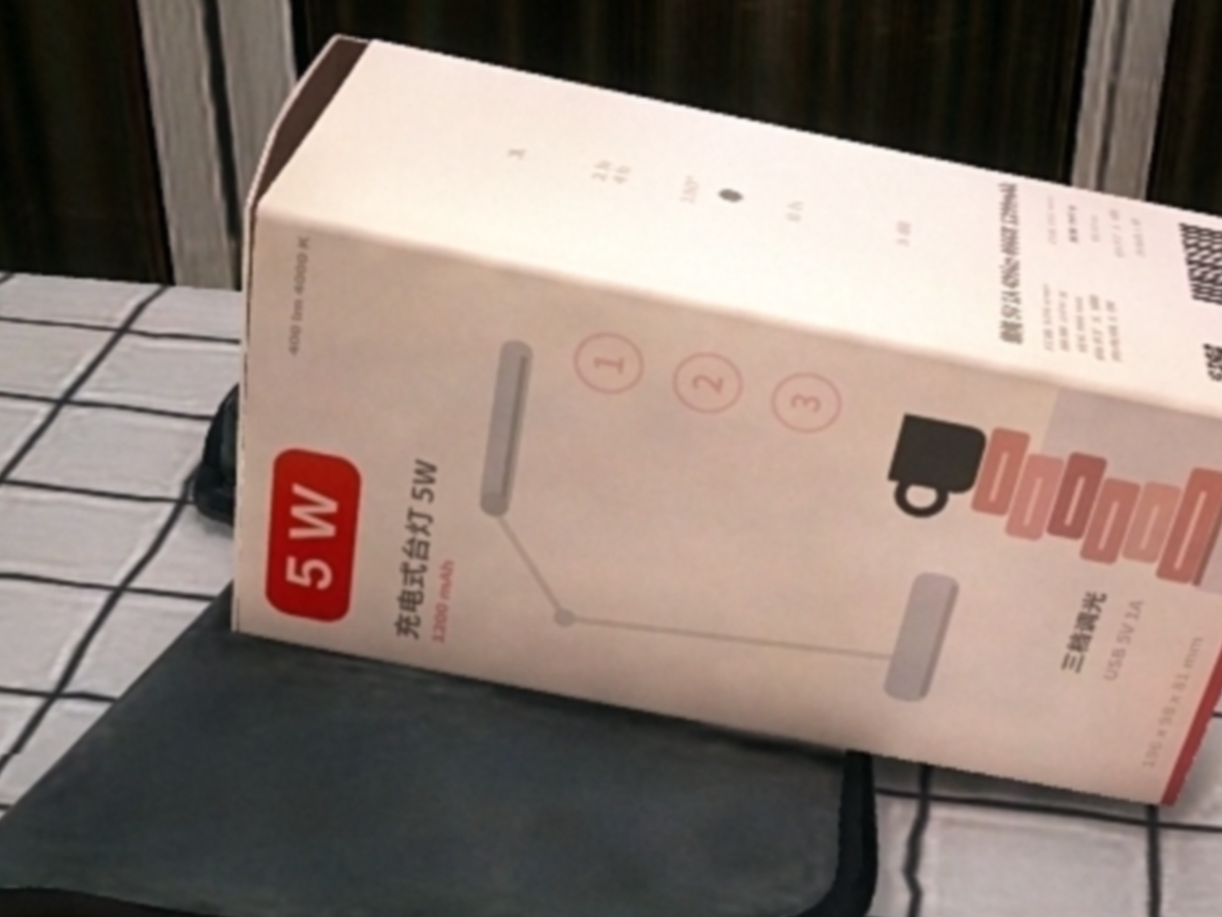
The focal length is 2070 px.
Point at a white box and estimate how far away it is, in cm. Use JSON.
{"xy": [768, 342], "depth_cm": 37.4}
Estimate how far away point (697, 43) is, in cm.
95.1
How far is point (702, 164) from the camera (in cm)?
41.8
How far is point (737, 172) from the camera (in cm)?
41.8
